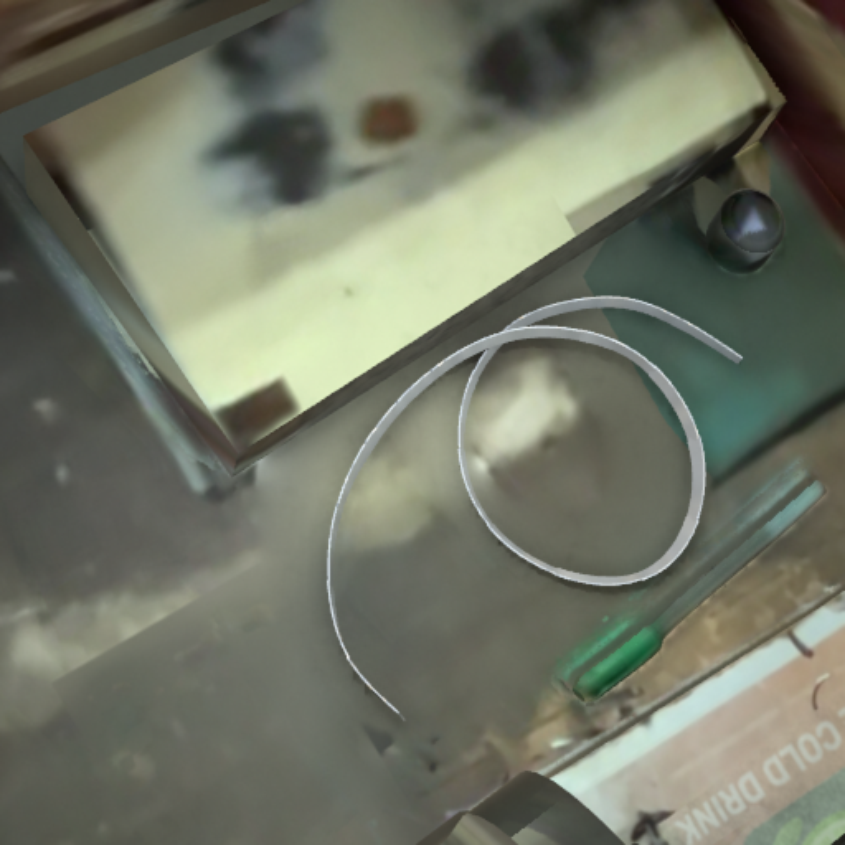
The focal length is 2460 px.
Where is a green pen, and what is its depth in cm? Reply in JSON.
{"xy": [703, 591], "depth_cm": 107.4}
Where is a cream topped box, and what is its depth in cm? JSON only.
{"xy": [284, 149], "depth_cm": 106.1}
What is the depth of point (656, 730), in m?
1.056
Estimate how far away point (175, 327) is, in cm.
103.8
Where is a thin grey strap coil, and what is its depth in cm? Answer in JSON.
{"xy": [522, 324], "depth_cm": 110.4}
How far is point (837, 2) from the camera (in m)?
1.076
